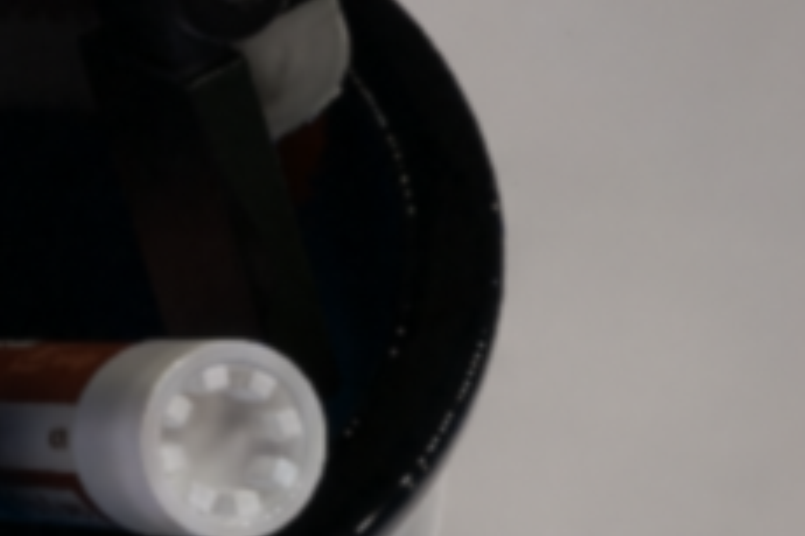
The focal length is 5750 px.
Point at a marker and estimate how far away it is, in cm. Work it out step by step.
Pixel: (229, 478)
Edges: (120, 343), (120, 528)
Size in pixels = 528 − 343 = 185 px
True size ≈ 1.7 cm
Depth = focal length × true size ÷ size in pixels = 5750 × 1.7 ÷ 185 = 52.8 cm
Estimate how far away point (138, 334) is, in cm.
61.2
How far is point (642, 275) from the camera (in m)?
0.651
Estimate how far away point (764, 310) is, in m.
0.649
